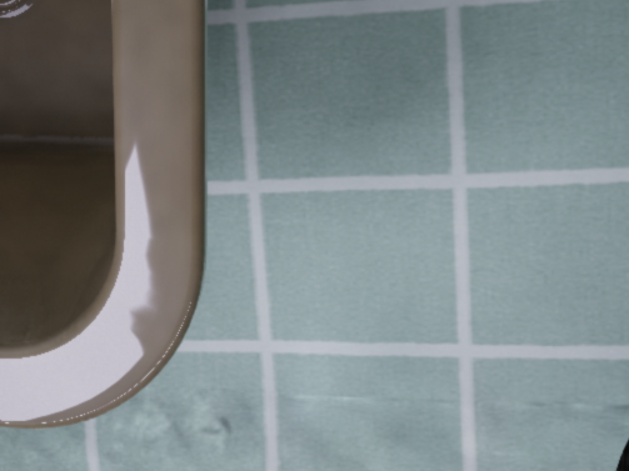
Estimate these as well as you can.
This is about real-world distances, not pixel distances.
From pixel (x=70, y=176) to pixel (x=264, y=34) it is 0.06 m.
In camera coordinates, pixel (x=70, y=176) has a depth of 0.25 m.
The estimated depth of pixel (x=610, y=260) from the camera is 0.25 m.
The picture puts pixel (x=428, y=89) at a depth of 0.25 m.
Measured from the camera, pixel (x=264, y=34) is 0.25 m away.
Pixel (x=318, y=44) appears at a camera distance of 0.25 m.
